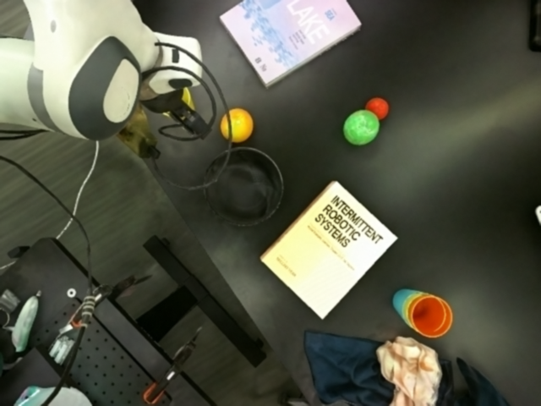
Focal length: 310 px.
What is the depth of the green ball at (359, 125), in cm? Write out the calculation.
Actual span ≈ 7.1 cm
Edges: (350, 116), (372, 138)
Apparent span = √((372 - 350)² + (138 - 116)²) = 31 px
Depth = focal length × actual span / apparent span = 310 × 7.1 / 31 = 71.0 cm
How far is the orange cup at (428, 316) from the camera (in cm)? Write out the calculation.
Actual span ≈ 8.0 cm
Edges: (416, 329), (444, 301)
Apparent span = √((444 - 416)² + (329 - 301)²) = 40 px
Depth = focal length × actual span / apparent span = 310 × 8.0 / 40 = 62.0 cm
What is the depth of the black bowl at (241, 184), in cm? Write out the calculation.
Actual span ≈ 16.4 cm
Edges: (224, 220), (269, 157)
Apparent span = √((269 - 224)² + (220 - 157)²) = 77 px
Depth = focal length × actual span / apparent span = 310 × 16.4 / 77 = 66.0 cm
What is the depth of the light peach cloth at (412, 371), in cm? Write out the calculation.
Actual span ≈ 11.4 cm
Edges: (385, 378), (440, 365)
Apparent span = √((440 - 385)² + (378 - 365)²) = 57 px
Depth = focal length × actual span / apparent span = 310 × 11.4 / 57 = 62.0 cm
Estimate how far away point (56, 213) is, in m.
1.487
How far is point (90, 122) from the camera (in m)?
0.326
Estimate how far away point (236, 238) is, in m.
0.735
